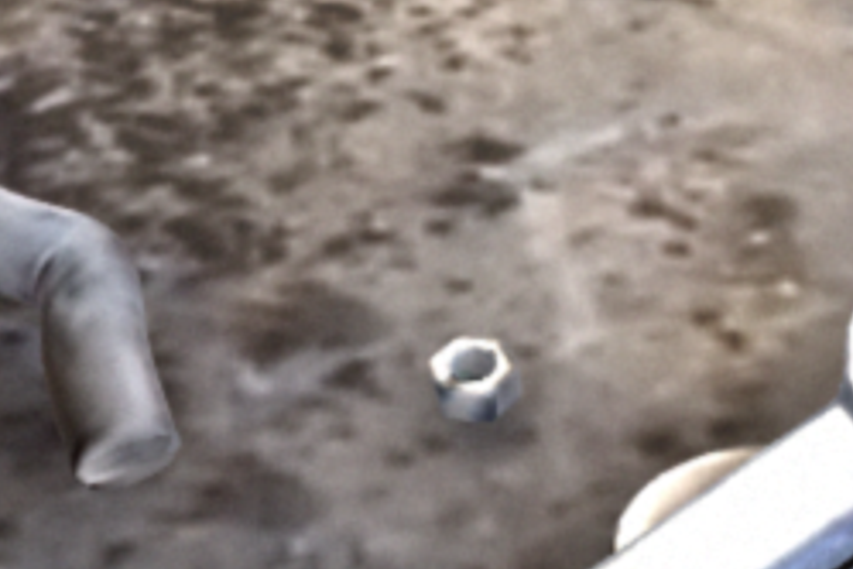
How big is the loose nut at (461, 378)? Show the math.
Actual span ≈ 1.1 cm
Endpoints: (429, 378), (519, 378)
Span in the image = 519 - 429 = 90 px
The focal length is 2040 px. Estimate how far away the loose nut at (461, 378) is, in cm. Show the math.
Depth = focal length × actual span / span in the image = 2040 × 1.1 / 90 = 24.9 cm
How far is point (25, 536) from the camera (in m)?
0.241
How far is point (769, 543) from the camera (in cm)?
21.9
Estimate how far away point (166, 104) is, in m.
0.296
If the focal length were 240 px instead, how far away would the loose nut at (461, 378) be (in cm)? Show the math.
Depth = focal length × actual span / span in the image = 240 × 1.1 / 90 = 2.9 cm
